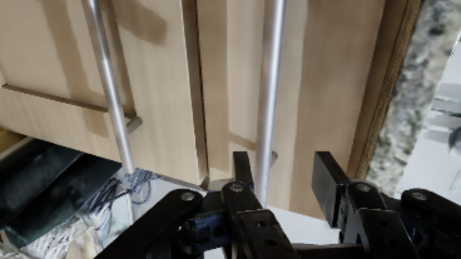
Q1. Is the gripper going to be short of point <221, 173> even after moving 60 millimeters in the direction it points? Return a boolean.
A1. true

Q2. To get the tool pointing straight at point <211, 79>, which way do I go and by how much?
A2. left 37 millimeters and up 31 millimeters

Q3. For this frame, decide whether the end effector is aligned with point <221, 173> to within 30 millimeters. Return a boolean.
A3. false

Q4. Ignoring left-right and up-down, how far ahead of the fingers along the tool axis is point <211, 79>?
A4. approx. 86 millimeters

